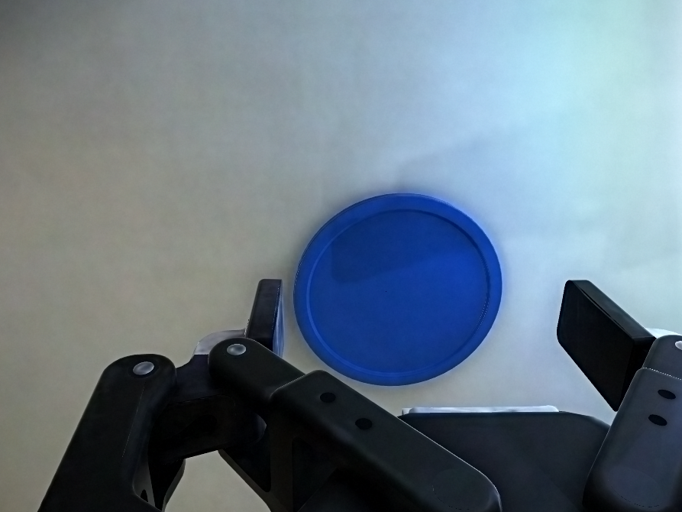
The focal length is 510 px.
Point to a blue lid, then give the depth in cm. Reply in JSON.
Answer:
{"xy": [439, 286], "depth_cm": 18.5}

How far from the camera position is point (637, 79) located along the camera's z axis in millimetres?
164

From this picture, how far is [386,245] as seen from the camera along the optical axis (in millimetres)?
178

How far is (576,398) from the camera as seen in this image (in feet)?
0.693

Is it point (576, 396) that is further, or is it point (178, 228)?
point (576, 396)

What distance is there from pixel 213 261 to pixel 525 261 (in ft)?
0.367

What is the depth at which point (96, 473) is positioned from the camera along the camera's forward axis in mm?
80

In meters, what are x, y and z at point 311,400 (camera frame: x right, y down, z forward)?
(-0.005, 0.025, 0.089)

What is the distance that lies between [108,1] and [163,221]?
67mm

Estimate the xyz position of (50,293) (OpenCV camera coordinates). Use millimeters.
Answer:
(-101, 13, 180)

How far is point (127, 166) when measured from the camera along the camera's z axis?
16.5cm

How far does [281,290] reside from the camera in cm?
15.2

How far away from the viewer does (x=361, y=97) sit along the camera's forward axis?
16.1cm

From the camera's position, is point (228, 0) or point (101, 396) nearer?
point (101, 396)

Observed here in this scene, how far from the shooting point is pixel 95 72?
0.505 ft

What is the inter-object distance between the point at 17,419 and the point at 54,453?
2.0 centimetres

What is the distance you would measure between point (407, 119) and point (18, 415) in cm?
18.1
